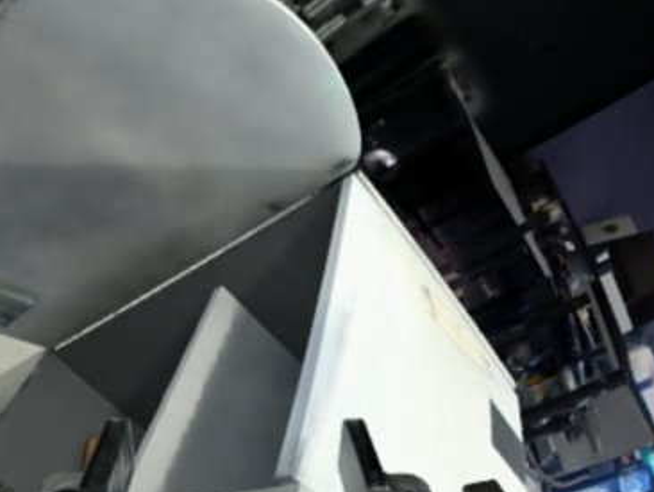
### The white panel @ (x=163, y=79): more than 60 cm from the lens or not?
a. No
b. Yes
a. No

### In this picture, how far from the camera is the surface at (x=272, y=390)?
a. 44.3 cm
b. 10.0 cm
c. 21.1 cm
a. 44.3 cm

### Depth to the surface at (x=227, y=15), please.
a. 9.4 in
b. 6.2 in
a. 9.4 in

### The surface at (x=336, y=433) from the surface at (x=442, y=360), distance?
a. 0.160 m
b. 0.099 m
a. 0.160 m

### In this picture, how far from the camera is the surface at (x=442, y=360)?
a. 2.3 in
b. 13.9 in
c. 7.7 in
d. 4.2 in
b. 13.9 in

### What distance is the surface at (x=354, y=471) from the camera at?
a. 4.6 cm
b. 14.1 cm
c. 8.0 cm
b. 14.1 cm

